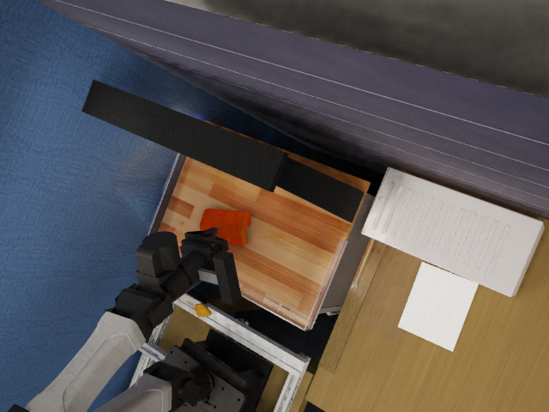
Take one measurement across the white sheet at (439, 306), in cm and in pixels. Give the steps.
Actual size ≈ 11.3 cm
Opposite edges: (409, 295), (465, 317)
Size in the image = sqrt((465 - 409)^2 + (317 - 295)^2) = 60 px
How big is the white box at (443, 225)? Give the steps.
Actual size ≈ 28.5 cm
Opposite edges: (375, 197), (530, 260)
Size in the image = sqrt((530 - 375)^2 + (260 - 197)^2) = 167 px
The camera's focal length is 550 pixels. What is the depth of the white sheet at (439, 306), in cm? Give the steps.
Distance from the camera = focal length * actual size / size in the image = 550 * 11.3 / 60 = 103.6 cm
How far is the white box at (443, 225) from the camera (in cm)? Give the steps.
Distance from the camera = focal length * actual size / size in the image = 550 * 28.5 / 167 = 93.9 cm
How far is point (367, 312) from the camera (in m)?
1.144
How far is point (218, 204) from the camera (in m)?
1.167
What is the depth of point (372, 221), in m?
1.037
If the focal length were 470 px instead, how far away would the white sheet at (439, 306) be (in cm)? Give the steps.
Distance from the camera = focal length * actual size / size in the image = 470 * 11.3 / 60 = 88.5 cm
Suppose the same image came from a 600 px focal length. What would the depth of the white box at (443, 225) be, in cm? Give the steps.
Distance from the camera = focal length * actual size / size in the image = 600 * 28.5 / 167 = 102.4 cm
